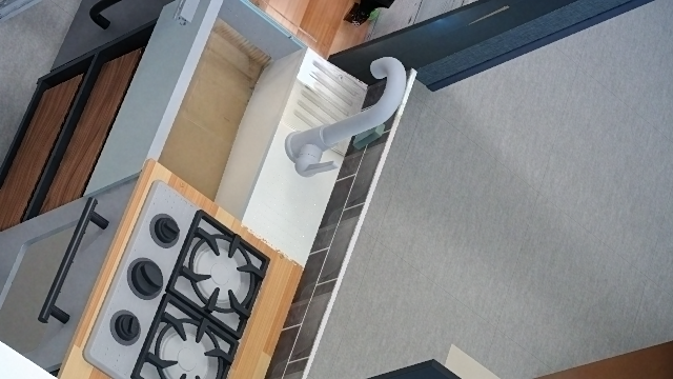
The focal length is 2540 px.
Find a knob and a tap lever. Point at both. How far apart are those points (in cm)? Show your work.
Knob: at (126, 330), depth ≈ 335.1 cm
Tap lever: at (310, 167), depth ≈ 357.3 cm
Difference across the image ≈ 32.3 cm
Depth difference = 357.3 − 335.1 = 22.2 cm
Straight-line distance = √(difference across the image² + depth difference²) = √(32.3² + 22.2²) = 39.2 cm
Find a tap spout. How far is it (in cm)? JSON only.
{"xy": [335, 134], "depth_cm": 356.9}
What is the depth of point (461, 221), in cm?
456.5
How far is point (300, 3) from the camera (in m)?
3.72
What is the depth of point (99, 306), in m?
3.37
